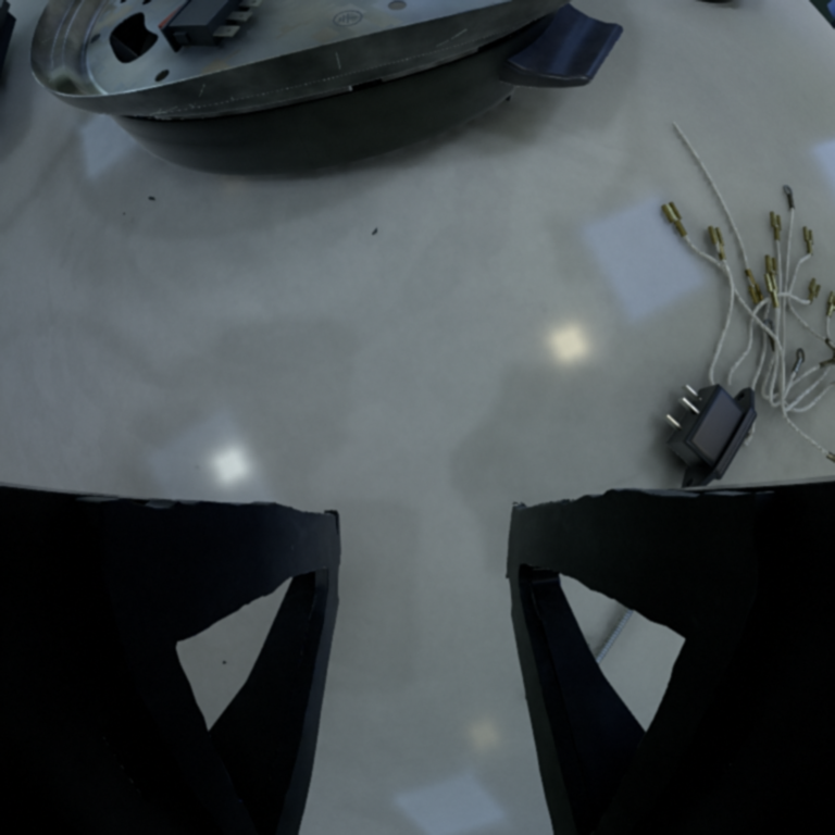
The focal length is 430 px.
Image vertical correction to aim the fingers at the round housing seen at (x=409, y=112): Up.
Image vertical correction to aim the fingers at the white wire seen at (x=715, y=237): Up.
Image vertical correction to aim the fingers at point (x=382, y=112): Up.
